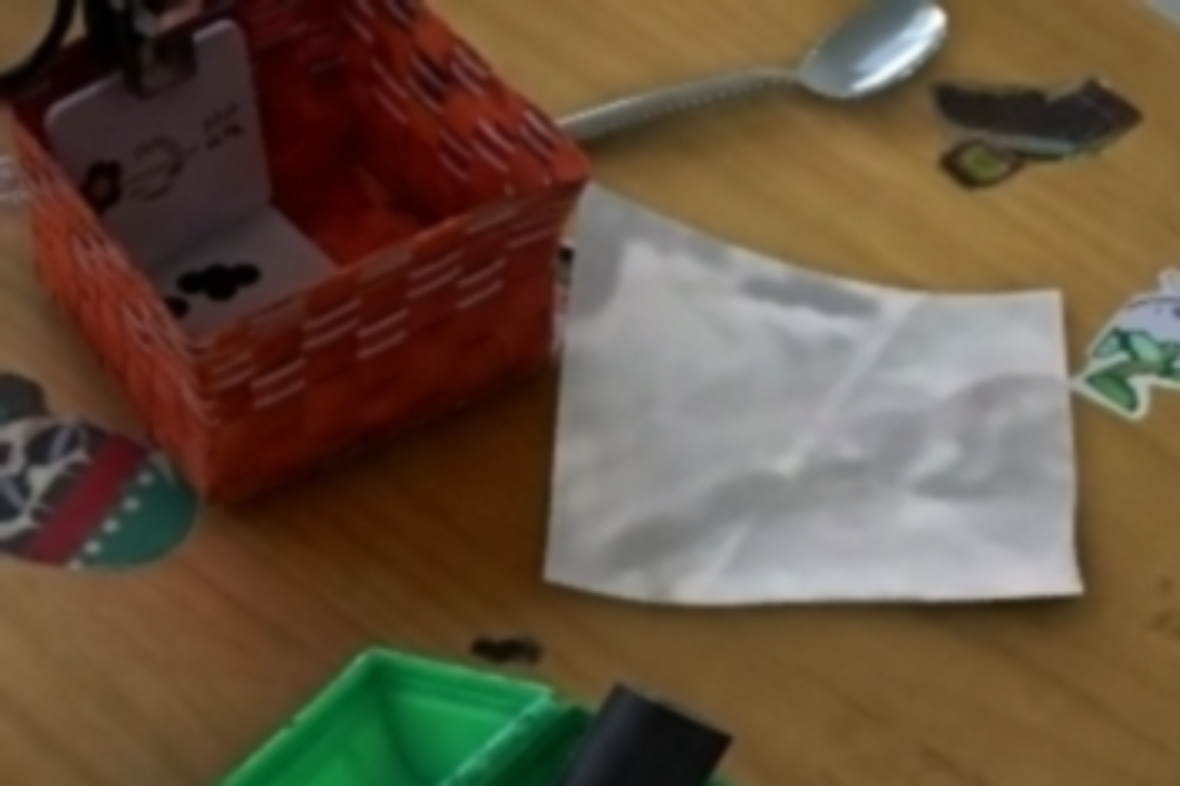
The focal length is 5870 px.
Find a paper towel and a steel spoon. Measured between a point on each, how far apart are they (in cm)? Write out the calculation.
Paper towel: pixel (827, 396), depth ≈ 177.1 cm
Steel spoon: pixel (860, 55), depth ≈ 187.3 cm
Offset in the image plane ≈ 11.3 cm
Depth offset = 187.3 − 177.1 = 10.2 cm
Straight-line distance = √(offset in the image plane² + depth offset²) = √(11.3² + 10.2²) = 15.2 cm
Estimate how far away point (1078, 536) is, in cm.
173.5
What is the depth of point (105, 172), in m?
1.758
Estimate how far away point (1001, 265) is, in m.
1.813
